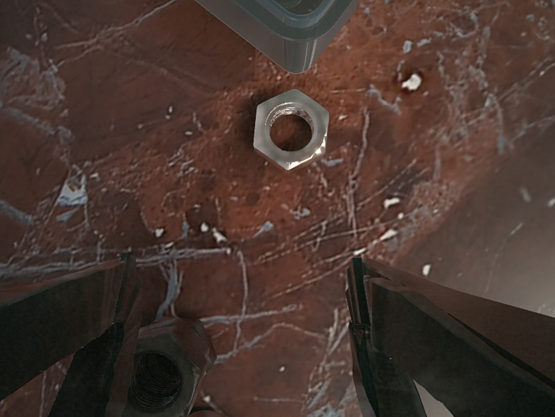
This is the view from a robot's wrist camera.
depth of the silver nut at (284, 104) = 16 centimetres
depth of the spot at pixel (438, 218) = 17 centimetres
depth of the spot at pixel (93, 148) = 18 centimetres
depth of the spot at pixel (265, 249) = 17 centimetres
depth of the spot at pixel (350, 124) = 18 centimetres
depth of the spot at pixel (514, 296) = 17 centimetres
